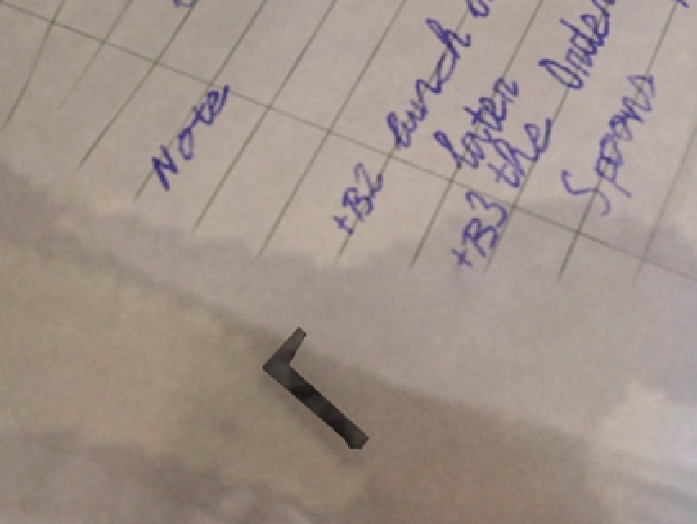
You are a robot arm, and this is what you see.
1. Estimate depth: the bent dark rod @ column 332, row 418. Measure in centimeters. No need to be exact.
11 centimetres
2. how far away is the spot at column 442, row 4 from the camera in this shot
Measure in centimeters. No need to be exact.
13 centimetres
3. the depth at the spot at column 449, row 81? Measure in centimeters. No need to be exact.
12 centimetres
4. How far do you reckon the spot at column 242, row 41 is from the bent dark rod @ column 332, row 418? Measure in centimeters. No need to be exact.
4 centimetres
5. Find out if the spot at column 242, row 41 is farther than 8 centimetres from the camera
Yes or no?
yes
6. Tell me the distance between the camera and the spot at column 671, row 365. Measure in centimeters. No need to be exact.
11 centimetres
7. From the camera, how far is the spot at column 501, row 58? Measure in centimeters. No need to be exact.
12 centimetres
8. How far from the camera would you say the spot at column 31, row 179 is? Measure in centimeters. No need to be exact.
12 centimetres
